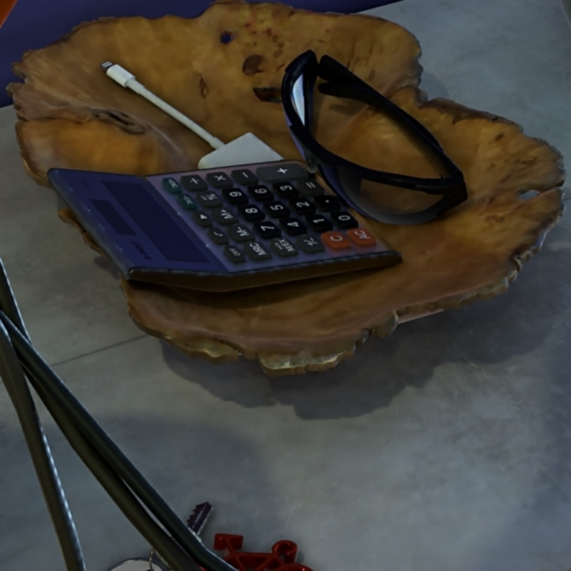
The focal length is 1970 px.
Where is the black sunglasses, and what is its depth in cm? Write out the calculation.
Position in the image: (404, 203)
Endpoints: (332, 192), (397, 105)
Size in pixels = √((397 − 332)² + (192 − 105)²) = 109 px
Real size ≈ 5.7 cm
Distance = focal length × real size ÷ size in pixels = 1970 × 5.7 ÷ 109 = 103.0 cm
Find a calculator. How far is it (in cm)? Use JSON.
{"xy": [207, 246], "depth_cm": 91.2}
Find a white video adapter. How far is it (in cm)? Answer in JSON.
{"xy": [249, 153], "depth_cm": 101.0}
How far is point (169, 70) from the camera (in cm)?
105.5
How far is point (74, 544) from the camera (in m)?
0.444
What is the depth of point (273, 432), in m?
0.870
